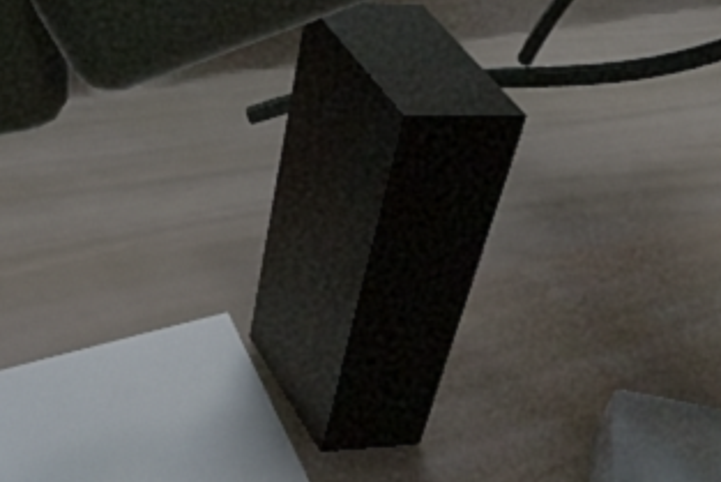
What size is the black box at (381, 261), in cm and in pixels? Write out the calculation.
Physical size ≈ 13.7 cm
Edges: (349, 449), (425, 7)
Apparent size = √((425 − 349)² + (449 − 7)²) = 448 px
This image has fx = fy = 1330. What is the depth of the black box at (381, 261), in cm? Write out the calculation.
Depth = focal length × physical size / apparent size = 1330 × 13.7 / 448 = 40.7 cm
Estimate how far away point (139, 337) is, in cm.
45.1
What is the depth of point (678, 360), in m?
0.498
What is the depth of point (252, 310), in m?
0.473
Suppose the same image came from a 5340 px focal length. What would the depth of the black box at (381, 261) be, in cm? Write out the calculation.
Depth = focal length × physical size / apparent size = 5340 × 13.7 / 448 = 163.3 cm
